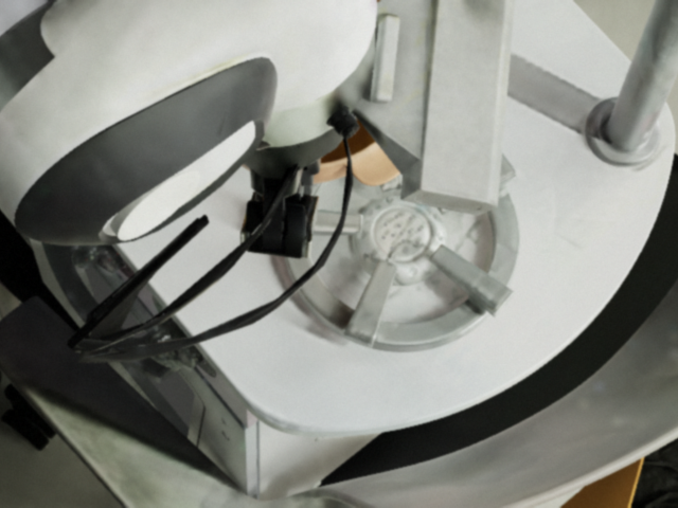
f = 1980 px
d(the play kitchen located at (412, 240), pixel (492, 295)) (centimeters) = 5.7
the play kitchen located at (412, 240) z distance from camera (centimeters) = 110.0
pixel (652, 344) depth value (centimeters) = 131.4
Distance (pixel (4, 247), pixel (213, 1)) (centimeters) = 92.8
pixel (652, 344) → pixel (204, 449) length (centimeters) = 30.8
farther from camera (pixel (385, 341) vs pixel (204, 449)) = pixel (204, 449)
sensor-to-pixel (492, 295) distance (centimeters) = 107.6
depth reading for pixel (213, 1) (centimeters) = 67.5
